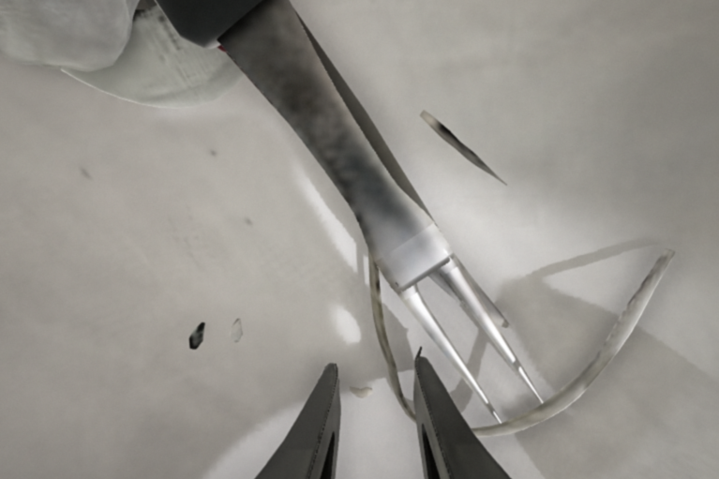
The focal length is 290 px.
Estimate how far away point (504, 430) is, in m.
0.097
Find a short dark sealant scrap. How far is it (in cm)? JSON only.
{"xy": [473, 157], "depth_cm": 7.7}
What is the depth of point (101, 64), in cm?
6.5
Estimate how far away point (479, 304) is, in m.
0.084
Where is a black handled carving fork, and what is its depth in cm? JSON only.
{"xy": [282, 63], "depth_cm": 4.2}
